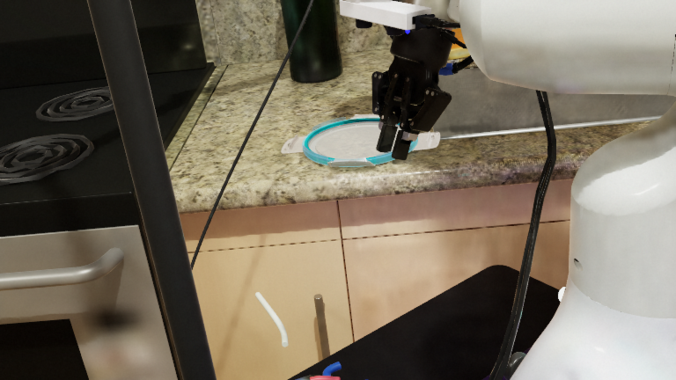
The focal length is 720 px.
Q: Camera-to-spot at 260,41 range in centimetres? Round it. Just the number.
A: 147
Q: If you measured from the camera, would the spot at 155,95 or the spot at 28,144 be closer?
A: spot at 28,144
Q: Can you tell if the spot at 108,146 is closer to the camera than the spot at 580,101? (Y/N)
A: Y.
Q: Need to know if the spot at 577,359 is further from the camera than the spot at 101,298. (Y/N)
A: N.
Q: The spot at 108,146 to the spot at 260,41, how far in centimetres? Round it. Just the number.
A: 49
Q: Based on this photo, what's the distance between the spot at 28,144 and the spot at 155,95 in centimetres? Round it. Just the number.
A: 26
